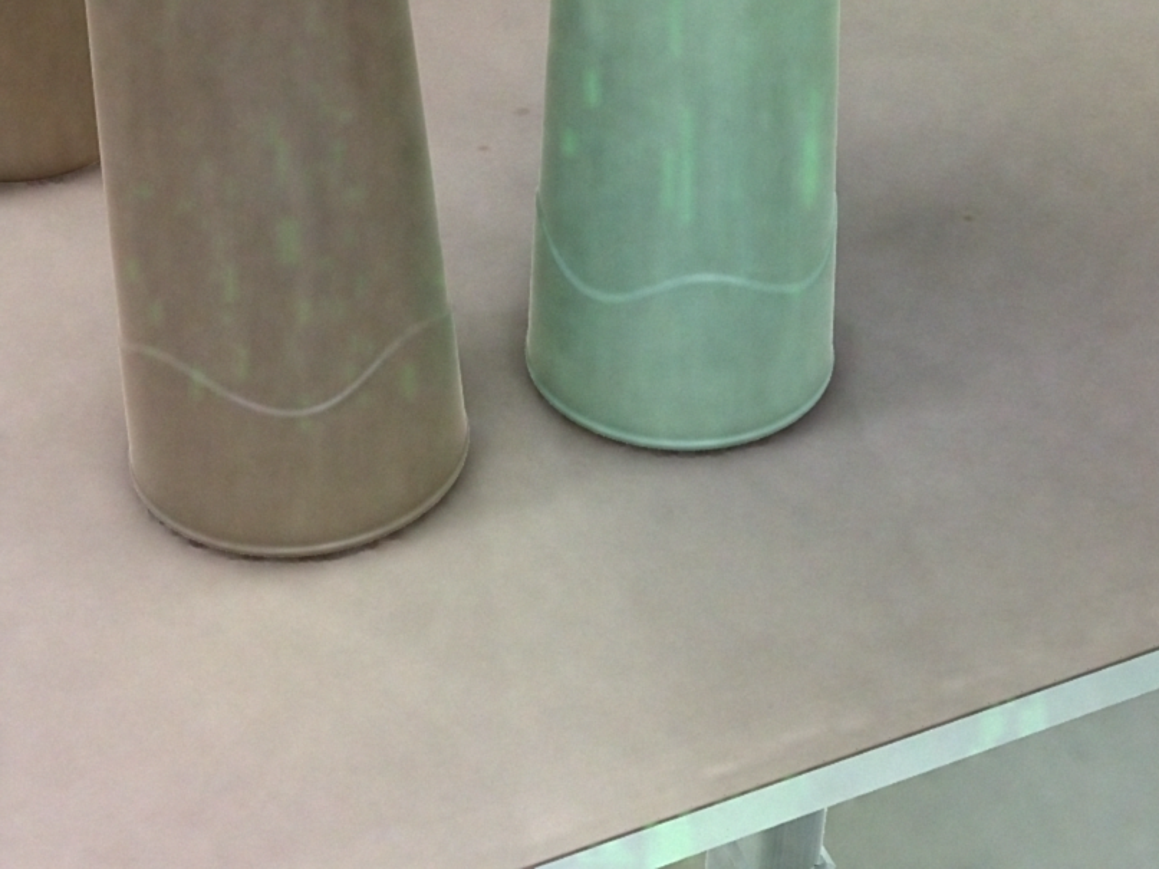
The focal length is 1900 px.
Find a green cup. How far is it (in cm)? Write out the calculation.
Location: (625, 200)
Endpoints: (535, 195), (837, 202)
Size in the image = sqrt((837 - 535)^2 + (202 - 195)^2) = 302 px
Actual size ≈ 8.0 cm
Depth = focal length * actual size / size in the image = 1900 * 8.0 / 302 = 50.3 cm
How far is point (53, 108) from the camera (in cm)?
59.0
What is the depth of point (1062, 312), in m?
0.580
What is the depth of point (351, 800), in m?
0.421
